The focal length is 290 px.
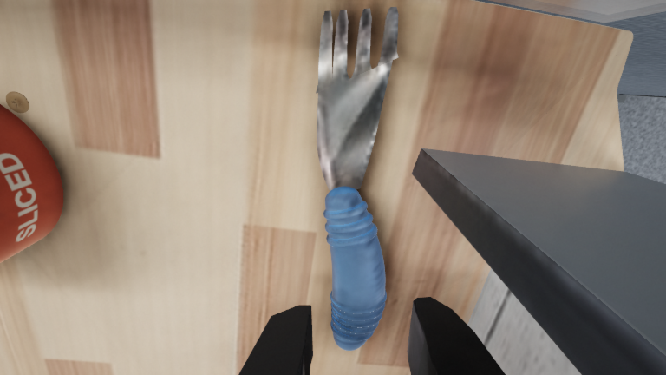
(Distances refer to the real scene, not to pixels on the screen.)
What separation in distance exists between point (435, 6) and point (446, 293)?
0.117 meters

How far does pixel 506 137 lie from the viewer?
0.356 feet

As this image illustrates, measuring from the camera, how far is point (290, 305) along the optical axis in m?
0.133

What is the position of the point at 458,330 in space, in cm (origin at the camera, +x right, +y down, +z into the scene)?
(3.4, 3.9, 7.9)

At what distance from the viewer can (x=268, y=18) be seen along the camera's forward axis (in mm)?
91

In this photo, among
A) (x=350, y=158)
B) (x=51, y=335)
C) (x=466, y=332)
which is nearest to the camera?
(x=466, y=332)

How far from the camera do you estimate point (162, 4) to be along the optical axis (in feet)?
0.292

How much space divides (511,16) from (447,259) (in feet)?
0.310

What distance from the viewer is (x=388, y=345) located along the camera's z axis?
0.145 m

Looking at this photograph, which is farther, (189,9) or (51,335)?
(51,335)

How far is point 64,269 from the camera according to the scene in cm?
12.1

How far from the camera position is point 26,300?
0.126m

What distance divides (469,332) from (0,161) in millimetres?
147

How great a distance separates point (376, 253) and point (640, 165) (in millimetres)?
1048

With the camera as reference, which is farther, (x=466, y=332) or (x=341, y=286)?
(x=341, y=286)

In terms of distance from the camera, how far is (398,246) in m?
0.124

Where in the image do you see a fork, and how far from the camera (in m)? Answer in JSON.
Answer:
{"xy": [349, 244], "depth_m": 0.100}

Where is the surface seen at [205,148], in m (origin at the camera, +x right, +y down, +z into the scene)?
(-0.047, -0.014, 0.106)
